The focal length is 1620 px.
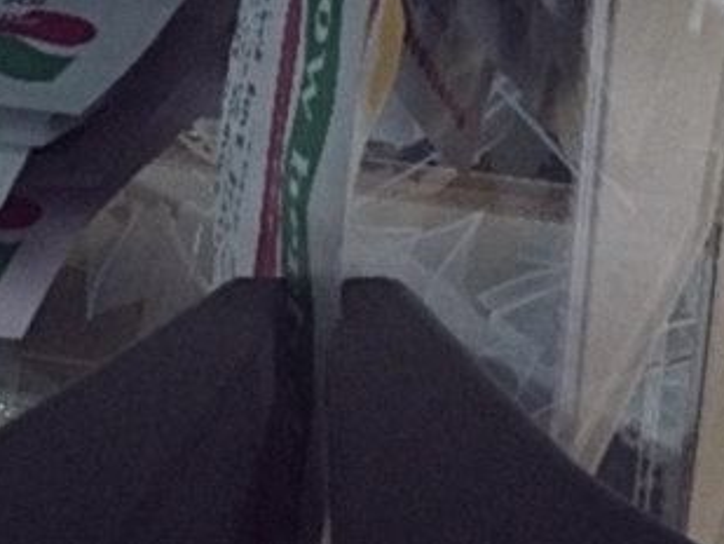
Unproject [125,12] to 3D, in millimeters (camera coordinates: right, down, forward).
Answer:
(-25, -28, 174)

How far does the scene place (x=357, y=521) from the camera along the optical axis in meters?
0.041

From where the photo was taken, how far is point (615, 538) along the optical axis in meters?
0.040

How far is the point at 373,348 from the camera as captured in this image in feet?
0.202

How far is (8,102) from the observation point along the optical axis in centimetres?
15.9

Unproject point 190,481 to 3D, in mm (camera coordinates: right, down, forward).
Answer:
(-5, 6, 48)

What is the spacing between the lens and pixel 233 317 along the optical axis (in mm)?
67

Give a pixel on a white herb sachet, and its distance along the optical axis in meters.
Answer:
(36,48), 0.169 meters

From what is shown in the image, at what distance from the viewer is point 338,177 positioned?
0.216 feet

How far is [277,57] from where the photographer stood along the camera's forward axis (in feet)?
0.274

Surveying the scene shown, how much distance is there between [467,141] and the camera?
21.6cm
